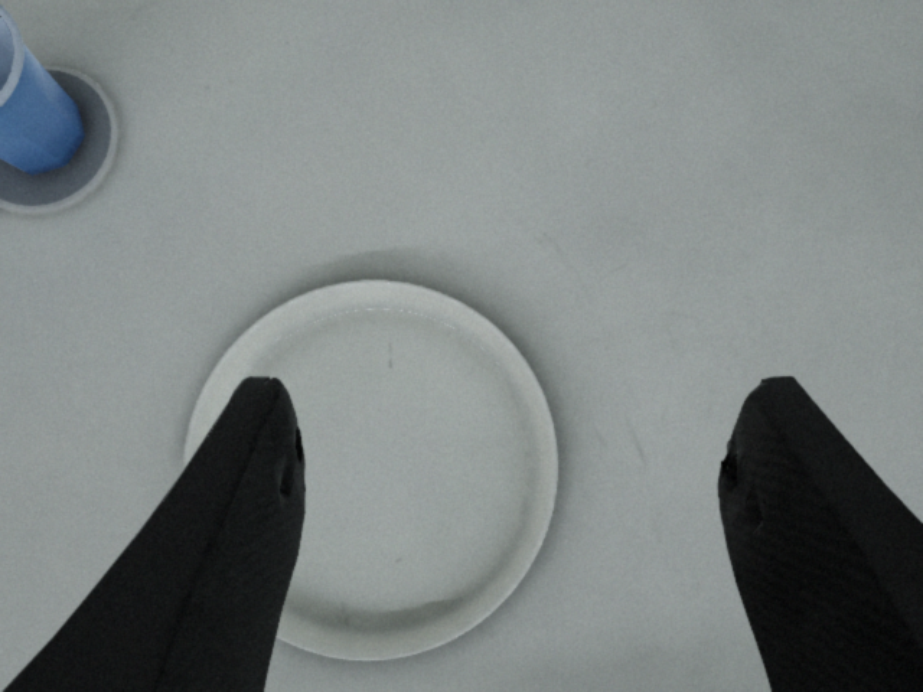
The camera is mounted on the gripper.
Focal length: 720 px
Question: Which direction, left or right, aligns the end effector with the spot at (669, 326)?
Answer: right

Question: If I'm looking through this camera, how far away is the spot at (74, 209)? In centimeters, please. Number only.
Answer: 39.9

Question: Say how far the tool tip is from the spot at (61, 172). In centimeters, please. Number only.
Answer: 39.1

Question: How far to go forward till I'm level with the spot at (669, 326)? In centimeters, please. Number only.
Answer: 21.6

Question: Find the left/right offset of the spot at (74, 209) relative to the tips of the gripper. In centimeters, please. Number only. Count left as positive.
Answer: 22.3

